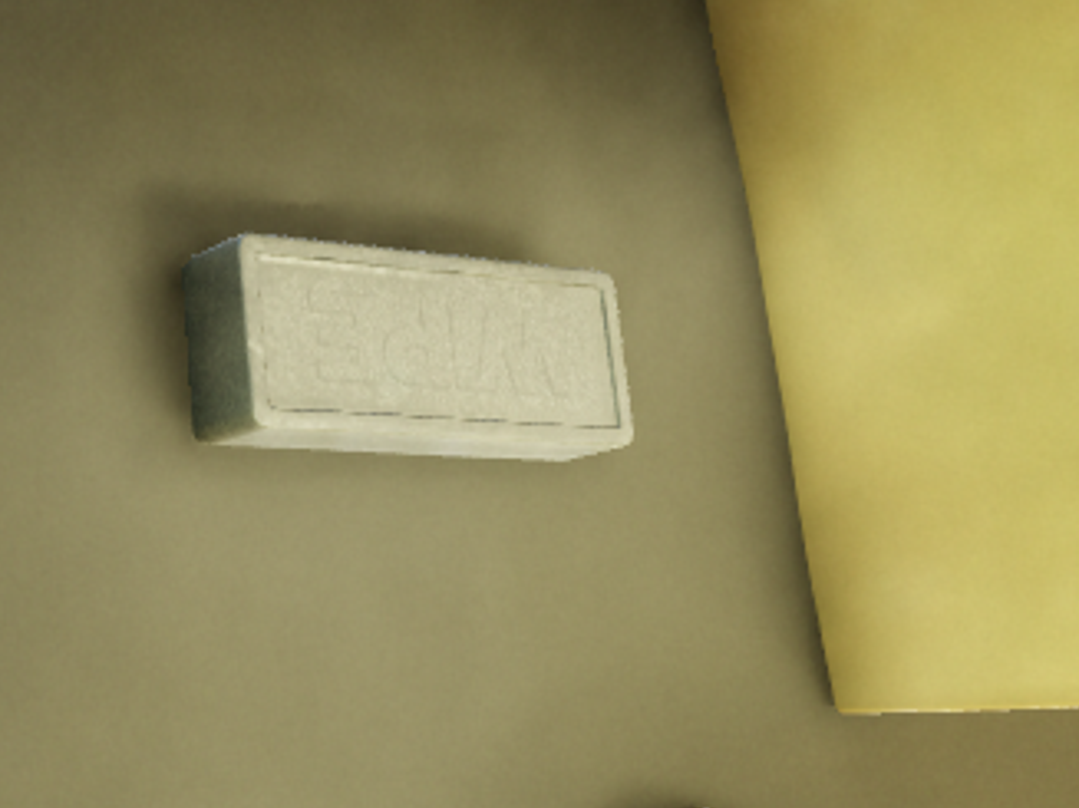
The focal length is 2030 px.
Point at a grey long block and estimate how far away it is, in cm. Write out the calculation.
Pixel: (532, 380)
Edge pixels: (402, 455), (412, 250)
Span in pixels = sqrt((412 - 402)^2 + (455 - 250)^2) = 205 px
Physical span: about 5.4 cm
Distance = focal length * physical span / span in pixels = 2030 * 5.4 / 205 = 53.5 cm
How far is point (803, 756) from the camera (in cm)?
60.9
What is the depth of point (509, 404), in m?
0.540
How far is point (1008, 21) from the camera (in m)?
0.570
